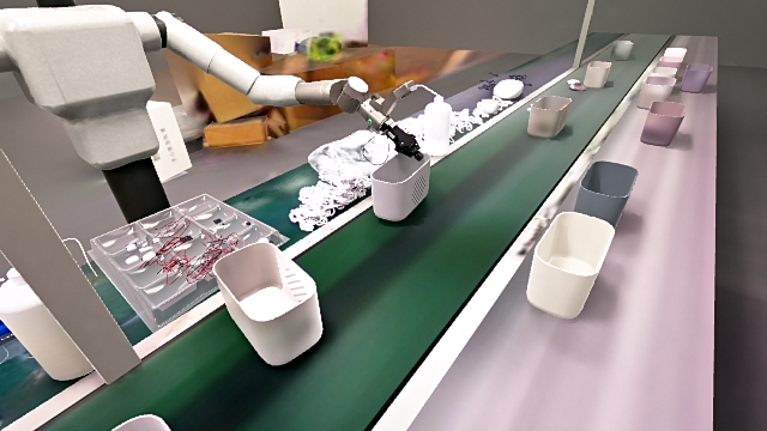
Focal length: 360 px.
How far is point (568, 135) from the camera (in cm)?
146.1
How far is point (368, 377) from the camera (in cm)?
58.3
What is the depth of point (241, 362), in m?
0.614
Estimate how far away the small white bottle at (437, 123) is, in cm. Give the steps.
True size ~ 17.9 cm
Endpoints: (435, 155), (439, 104)
Apparent size = sqrt((439 - 435)**2 + (155 - 104)**2) = 51 px
Depth = focal length * true size / apparent size = 360 * 17.9 / 51 = 126.4 cm
